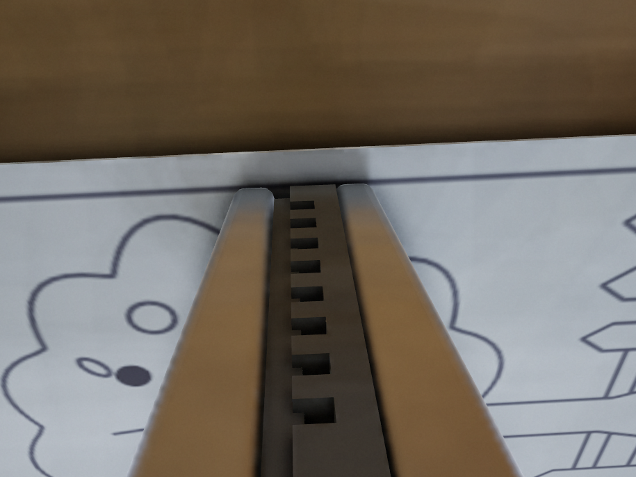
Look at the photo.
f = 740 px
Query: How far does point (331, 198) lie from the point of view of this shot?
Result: Depth: 6.1 centimeters.
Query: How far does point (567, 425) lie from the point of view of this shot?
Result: Depth: 9.8 centimeters.
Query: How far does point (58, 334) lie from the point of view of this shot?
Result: Depth: 8.0 centimeters.
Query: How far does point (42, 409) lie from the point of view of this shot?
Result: Depth: 9.0 centimeters.
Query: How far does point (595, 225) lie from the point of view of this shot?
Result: Depth: 7.2 centimeters.
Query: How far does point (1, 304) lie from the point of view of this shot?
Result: Depth: 7.6 centimeters.
